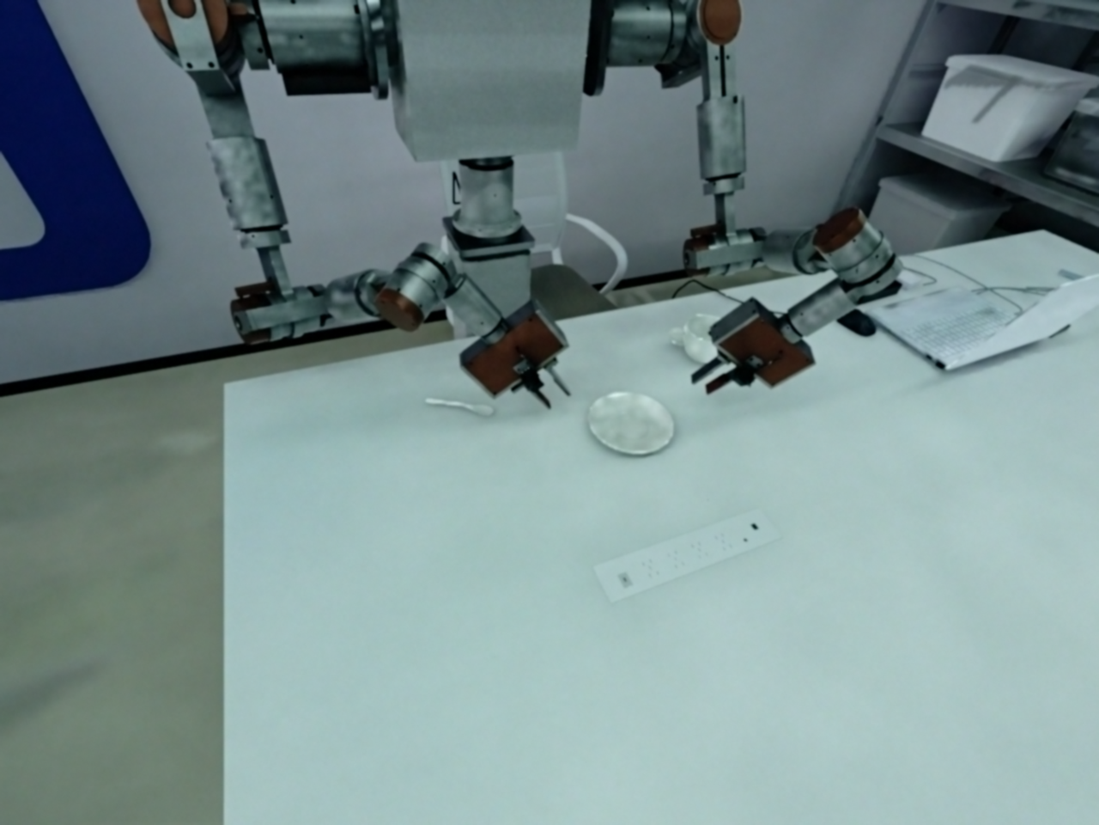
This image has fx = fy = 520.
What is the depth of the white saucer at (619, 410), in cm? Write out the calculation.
Physical size: about 14.9 cm
Opposite edges: (589, 412), (673, 433)
Size in the image = sqrt((673 - 589)^2 + (433 - 412)^2) = 87 px
Distance from the camera = focal length * physical size / size in the image = 520 * 14.9 / 87 = 89.1 cm
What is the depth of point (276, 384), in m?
0.960
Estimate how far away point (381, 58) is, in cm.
72.3
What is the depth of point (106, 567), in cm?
144.7
